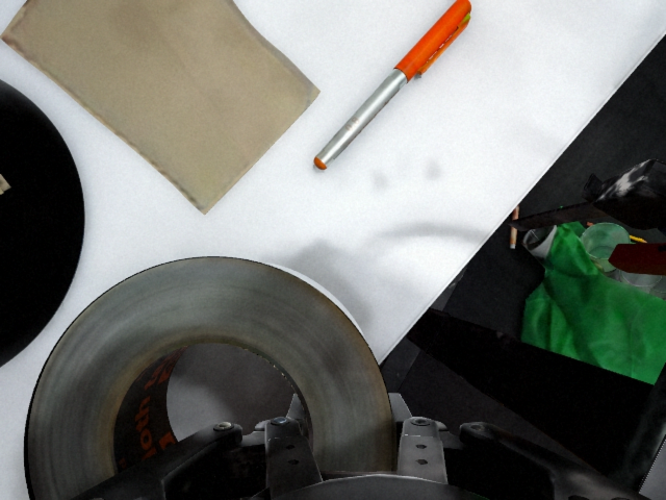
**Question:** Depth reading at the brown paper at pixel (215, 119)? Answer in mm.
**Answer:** 242 mm.

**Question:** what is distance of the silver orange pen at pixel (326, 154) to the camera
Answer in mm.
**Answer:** 235 mm.

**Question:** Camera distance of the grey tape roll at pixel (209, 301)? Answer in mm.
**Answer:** 162 mm.

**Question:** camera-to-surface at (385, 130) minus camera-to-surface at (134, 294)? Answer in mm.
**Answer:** 86 mm.

